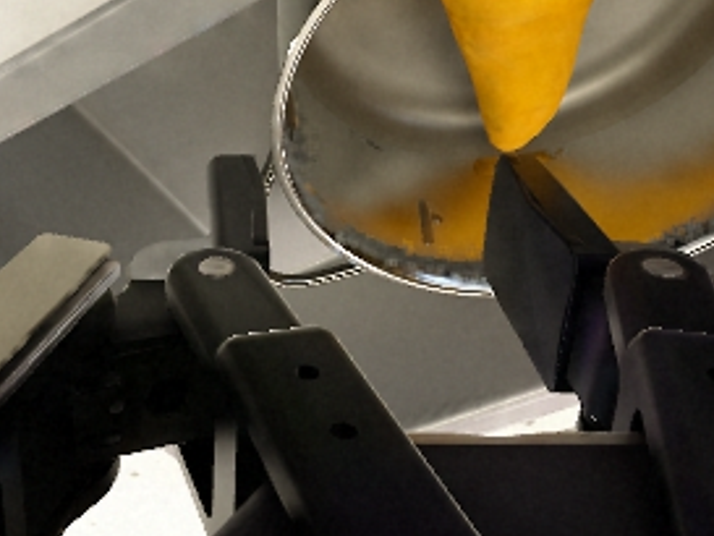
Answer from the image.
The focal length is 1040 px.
Q1. How far away does the surface at (205, 385) sit from the point where this was shot?
[A] 4.9 inches
[B] 7.8 inches
A1. [A]

Q2. which one is more distant the surface at (315, 64) or the surface at (349, 430)
[A] the surface at (349, 430)
[B] the surface at (315, 64)
A2. [B]

Q3. Which one is closer up, the surface at (500, 210) or the surface at (262, 71)?
[A] the surface at (500, 210)
[B] the surface at (262, 71)
A3. [A]

Q4. How far is the surface at (153, 223) from where the picture was taken?
[A] 12.3 inches
[B] 19.7 inches
[C] 7.7 inches
A4. [A]

Q5. Could you estimate how far the surface at (260, 325) is from the camera?
[A] 15.2 inches
[B] 4.5 inches
[C] 2.4 inches
[D] 8.2 inches
A5. [B]

Q6. what's the real distance the surface at (349, 430) to the surface at (262, 71)
[A] 17.6 inches
[B] 3.9 inches
[C] 37.6 inches
[D] 8.3 inches
A6. [D]

